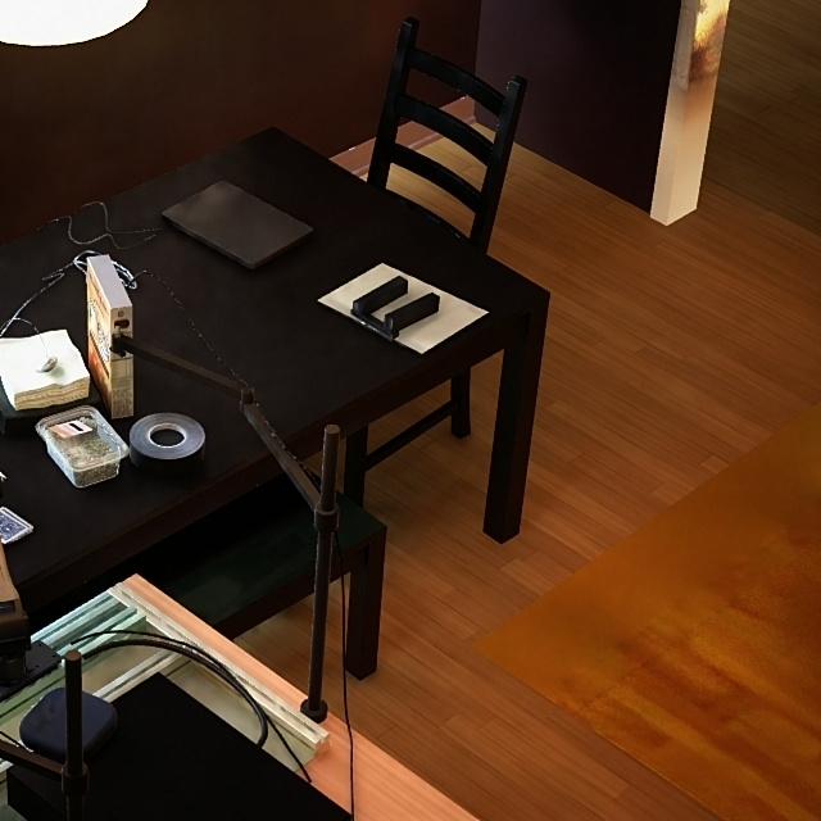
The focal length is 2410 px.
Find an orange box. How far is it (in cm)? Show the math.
Pixel: (112, 312)
Endpoints: (108, 254), (111, 419)
Size in the image = sqrt((111 - 108)^2 + (419 - 254)^2) = 165 px
Physical size ≈ 34.7 cm
Depth = focal length * physical size / size in the image = 2410 * 34.7 / 165 = 506.8 cm
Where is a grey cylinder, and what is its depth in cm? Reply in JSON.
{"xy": [189, 463], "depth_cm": 495.3}
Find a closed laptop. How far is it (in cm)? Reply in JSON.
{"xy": [266, 235], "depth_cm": 565.0}
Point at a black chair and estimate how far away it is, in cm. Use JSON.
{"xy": [398, 77], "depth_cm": 600.6}
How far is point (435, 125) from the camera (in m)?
5.990
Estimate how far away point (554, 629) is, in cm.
575.3
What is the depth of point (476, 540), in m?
5.995
